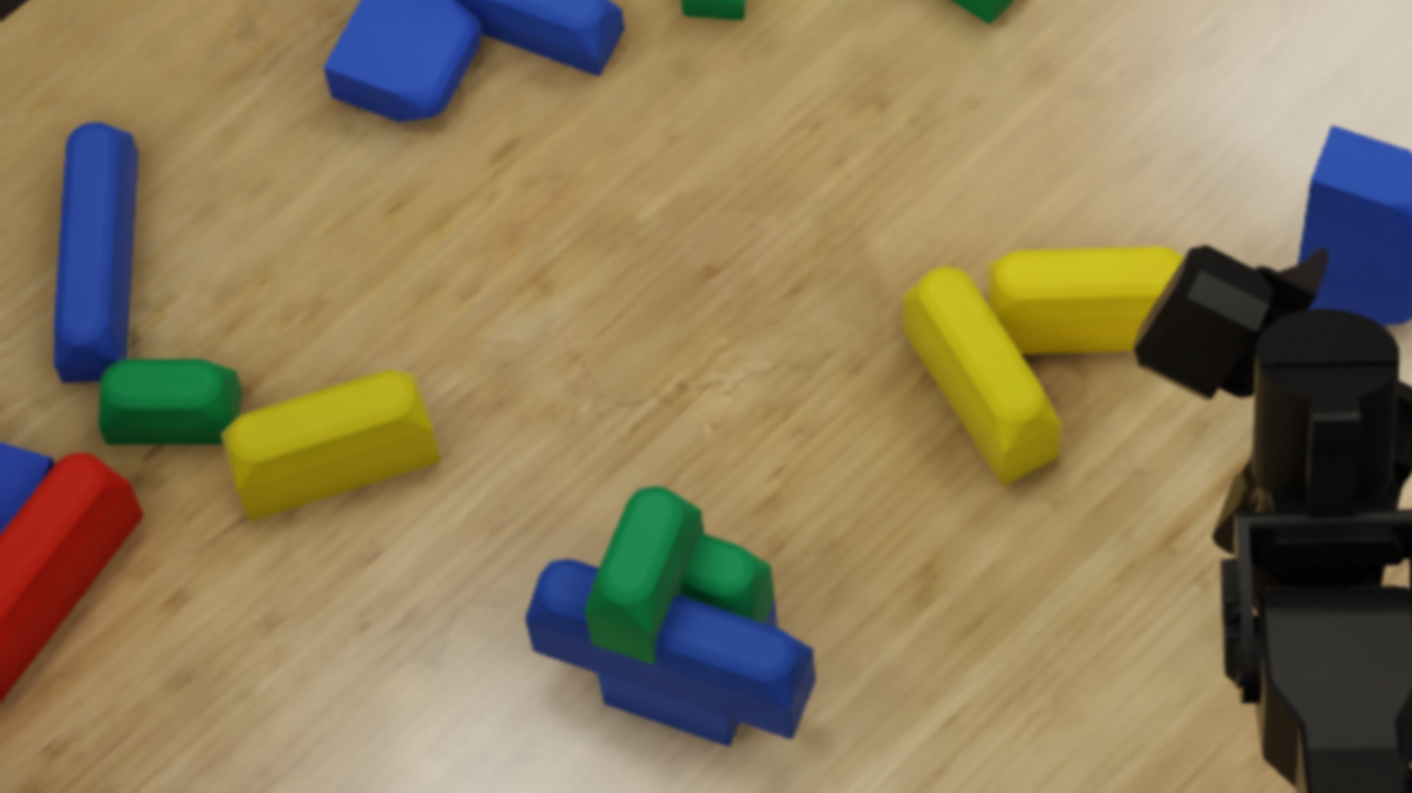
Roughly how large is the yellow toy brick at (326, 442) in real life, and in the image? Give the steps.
Physical size ≈ 9.6 cm
Endpoints: (232, 472), (427, 411)
Size in pixels = √((427 − 232)² + (472 − 411)²) = 204 px
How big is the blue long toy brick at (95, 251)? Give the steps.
Physical size ≈ 13.0 cm
Endpoints: (88, 380), (103, 122)
Size in pixels = √((103 − 88)² + (380 − 122)²) = 258 px
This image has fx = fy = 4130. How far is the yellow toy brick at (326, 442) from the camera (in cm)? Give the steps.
Depth = focal length × physical size / size in pixels = 4130 × 9.6 / 204 = 194.4 cm
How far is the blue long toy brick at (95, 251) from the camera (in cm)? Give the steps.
Depth = focal length × physical size / size in pixels = 4130 × 13.0 / 258 = 208.1 cm
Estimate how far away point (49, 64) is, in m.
2.110
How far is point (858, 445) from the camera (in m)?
1.996
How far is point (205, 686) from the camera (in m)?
1.945
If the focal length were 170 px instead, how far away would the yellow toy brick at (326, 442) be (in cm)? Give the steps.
Depth = focal length × physical size / size in pixels = 170 × 9.6 / 204 = 8.0 cm
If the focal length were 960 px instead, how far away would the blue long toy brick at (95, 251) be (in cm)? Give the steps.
Depth = focal length × physical size / size in pixels = 960 × 13.0 / 258 = 48.4 cm
